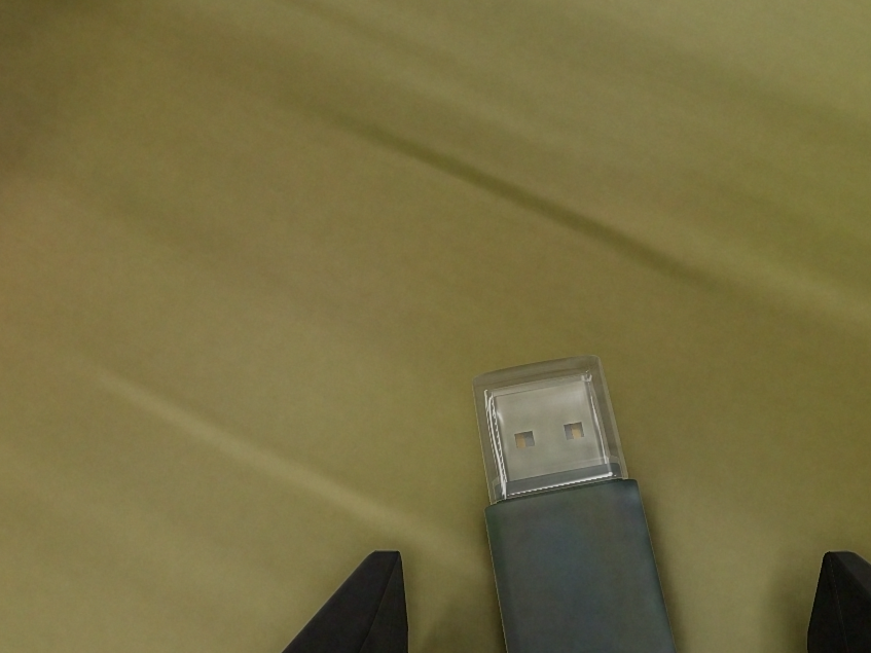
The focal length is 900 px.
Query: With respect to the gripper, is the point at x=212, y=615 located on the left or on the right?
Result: left
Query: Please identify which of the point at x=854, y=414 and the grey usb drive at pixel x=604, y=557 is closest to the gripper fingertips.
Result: the grey usb drive at pixel x=604, y=557
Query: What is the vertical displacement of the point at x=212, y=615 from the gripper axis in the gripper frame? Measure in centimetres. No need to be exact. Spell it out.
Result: one centimetre down
